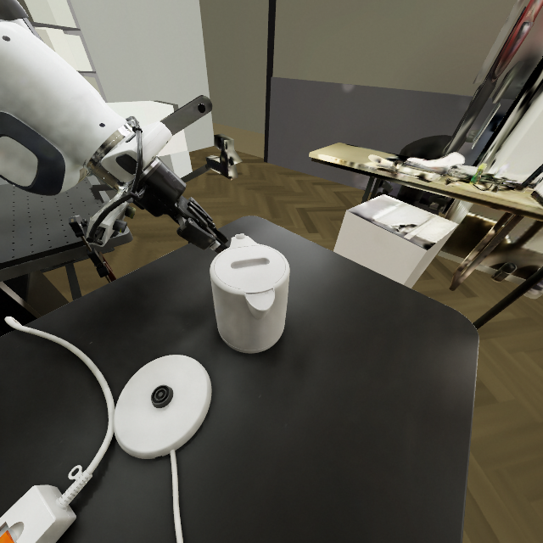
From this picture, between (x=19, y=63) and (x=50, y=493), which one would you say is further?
(x=50, y=493)

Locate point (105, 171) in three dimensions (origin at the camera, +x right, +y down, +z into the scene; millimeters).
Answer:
(-217, -131, 281)

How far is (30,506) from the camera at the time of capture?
0.220 m

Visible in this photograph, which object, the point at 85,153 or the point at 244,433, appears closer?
the point at 85,153

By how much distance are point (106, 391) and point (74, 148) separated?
0.340m

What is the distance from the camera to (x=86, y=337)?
0.397 metres

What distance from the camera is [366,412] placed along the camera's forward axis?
0.334m

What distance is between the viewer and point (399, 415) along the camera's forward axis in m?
0.334

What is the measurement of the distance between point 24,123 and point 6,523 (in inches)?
16.58

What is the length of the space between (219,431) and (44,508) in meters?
0.181

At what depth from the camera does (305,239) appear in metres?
0.670

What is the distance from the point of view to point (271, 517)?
25.0 centimetres

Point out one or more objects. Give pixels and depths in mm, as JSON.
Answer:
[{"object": "white electric kettle", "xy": [233, 273], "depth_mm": 310}, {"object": "white power strip", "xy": [53, 511], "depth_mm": 220}, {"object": "kettle power cable", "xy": [178, 525], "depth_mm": 238}, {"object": "extension cord cable", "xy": [111, 413], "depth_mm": 307}]

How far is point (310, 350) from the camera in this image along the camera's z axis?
1.323 feet

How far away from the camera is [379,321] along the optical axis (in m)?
0.460

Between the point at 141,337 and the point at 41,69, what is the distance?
37.9 centimetres

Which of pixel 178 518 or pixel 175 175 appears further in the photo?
pixel 175 175

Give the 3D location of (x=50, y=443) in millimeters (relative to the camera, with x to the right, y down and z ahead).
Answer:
(-295, 230, 286)
